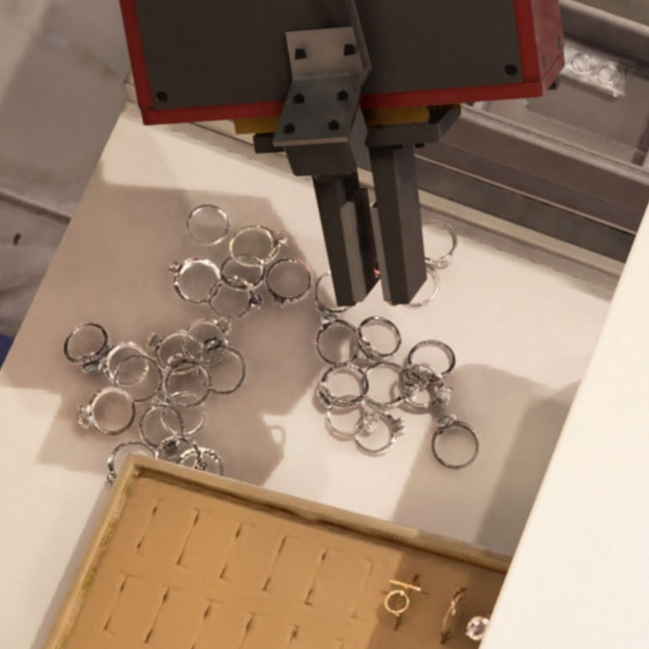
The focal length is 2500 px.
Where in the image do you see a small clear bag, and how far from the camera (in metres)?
[579,67], 1.059 metres

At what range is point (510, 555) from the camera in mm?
963

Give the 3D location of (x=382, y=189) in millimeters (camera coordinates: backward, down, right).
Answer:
(-898, -49, 21)

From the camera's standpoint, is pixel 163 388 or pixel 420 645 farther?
pixel 163 388

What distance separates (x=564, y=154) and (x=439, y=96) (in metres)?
0.160

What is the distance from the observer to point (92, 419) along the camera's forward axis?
41.93 inches

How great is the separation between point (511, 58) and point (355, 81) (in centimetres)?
5.6

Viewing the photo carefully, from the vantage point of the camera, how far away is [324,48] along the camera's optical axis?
87.5 centimetres

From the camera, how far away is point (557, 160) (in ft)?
3.374

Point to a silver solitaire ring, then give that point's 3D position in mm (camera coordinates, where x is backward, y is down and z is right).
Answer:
(276, 238), at (-1091, -38, -21)

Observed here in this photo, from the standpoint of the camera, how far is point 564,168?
1.033 meters

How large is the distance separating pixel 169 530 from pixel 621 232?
0.235 metres

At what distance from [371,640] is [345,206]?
0.180 m

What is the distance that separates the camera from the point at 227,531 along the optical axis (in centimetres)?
101.3

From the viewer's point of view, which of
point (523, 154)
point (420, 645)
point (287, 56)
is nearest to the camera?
point (287, 56)

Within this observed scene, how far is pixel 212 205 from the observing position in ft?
3.605

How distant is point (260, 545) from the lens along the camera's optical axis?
1006mm

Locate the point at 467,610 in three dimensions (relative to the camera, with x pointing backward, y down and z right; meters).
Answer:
(-0.968, 0.111, 0.056)

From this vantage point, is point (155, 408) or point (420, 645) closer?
point (420, 645)
